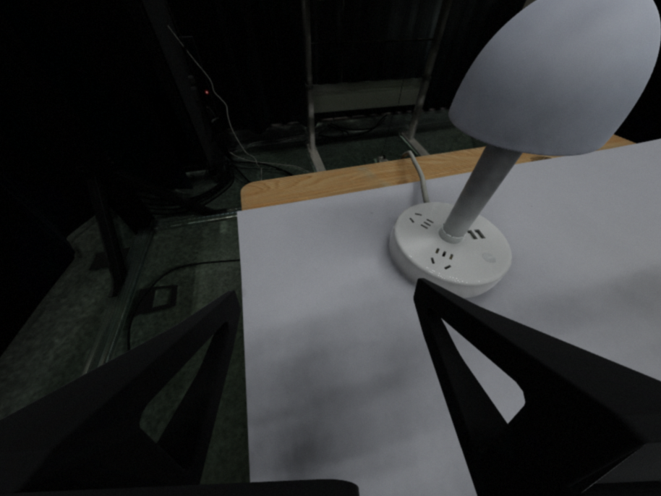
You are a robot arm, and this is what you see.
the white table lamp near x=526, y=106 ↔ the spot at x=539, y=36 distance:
28 mm
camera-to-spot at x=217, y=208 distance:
1206 mm
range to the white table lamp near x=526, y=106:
117 mm
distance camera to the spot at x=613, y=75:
103 mm
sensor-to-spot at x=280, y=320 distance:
207 mm
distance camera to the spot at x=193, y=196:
1266 mm
